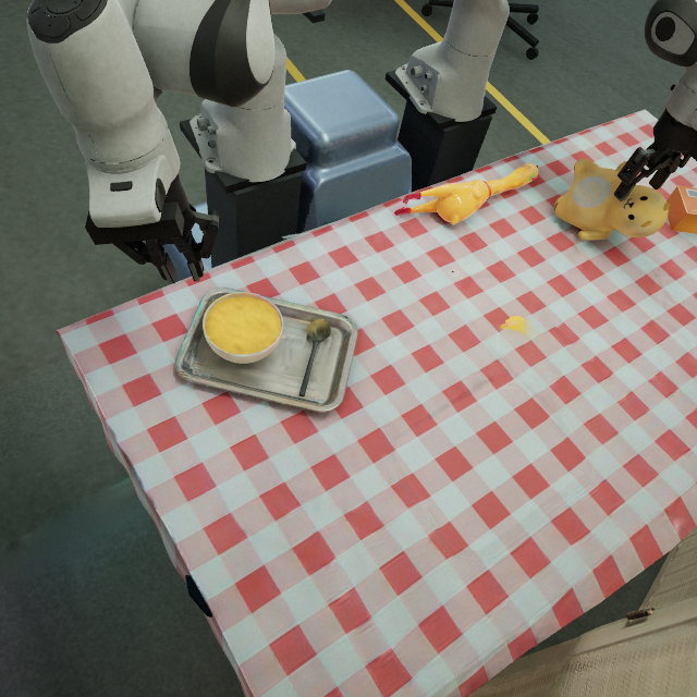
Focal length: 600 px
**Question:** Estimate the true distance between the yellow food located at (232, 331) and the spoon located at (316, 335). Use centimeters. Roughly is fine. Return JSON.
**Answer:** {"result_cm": 14}

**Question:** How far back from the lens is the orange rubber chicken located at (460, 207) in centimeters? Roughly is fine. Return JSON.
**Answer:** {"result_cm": 109}

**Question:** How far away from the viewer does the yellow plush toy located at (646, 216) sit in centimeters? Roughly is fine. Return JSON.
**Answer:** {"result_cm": 104}

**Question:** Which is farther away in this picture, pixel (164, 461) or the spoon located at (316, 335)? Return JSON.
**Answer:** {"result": "spoon located at (316, 335)"}

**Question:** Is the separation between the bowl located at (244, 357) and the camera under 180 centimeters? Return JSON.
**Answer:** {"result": true}

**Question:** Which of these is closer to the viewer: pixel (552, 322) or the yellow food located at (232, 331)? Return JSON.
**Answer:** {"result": "yellow food located at (232, 331)"}

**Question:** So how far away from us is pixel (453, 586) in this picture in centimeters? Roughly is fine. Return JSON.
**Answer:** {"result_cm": 76}

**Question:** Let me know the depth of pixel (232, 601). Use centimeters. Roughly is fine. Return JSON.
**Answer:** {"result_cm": 71}

